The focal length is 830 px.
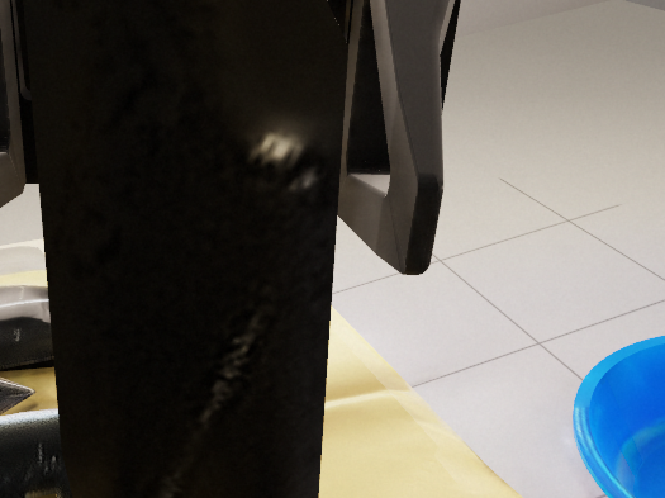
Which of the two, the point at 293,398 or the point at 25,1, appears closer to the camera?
the point at 25,1

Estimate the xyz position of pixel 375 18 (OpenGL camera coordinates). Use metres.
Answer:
(0.007, 0.039, -0.140)

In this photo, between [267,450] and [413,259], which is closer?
[267,450]

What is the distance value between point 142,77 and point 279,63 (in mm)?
11

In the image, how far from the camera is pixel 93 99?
67mm

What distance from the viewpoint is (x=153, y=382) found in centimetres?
8.4

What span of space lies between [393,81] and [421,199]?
0.023 m

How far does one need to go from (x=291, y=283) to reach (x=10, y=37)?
11.0 cm

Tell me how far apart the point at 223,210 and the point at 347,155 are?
0.319ft

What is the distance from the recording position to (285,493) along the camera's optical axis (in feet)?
0.315

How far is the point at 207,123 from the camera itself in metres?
0.070

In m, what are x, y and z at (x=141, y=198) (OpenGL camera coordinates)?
(-0.017, 0.005, -0.073)

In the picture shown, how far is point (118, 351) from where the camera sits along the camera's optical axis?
81 mm

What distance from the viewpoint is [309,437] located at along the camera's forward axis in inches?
3.66

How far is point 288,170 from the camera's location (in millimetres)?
73

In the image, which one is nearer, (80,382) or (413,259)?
(80,382)

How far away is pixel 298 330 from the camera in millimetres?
84
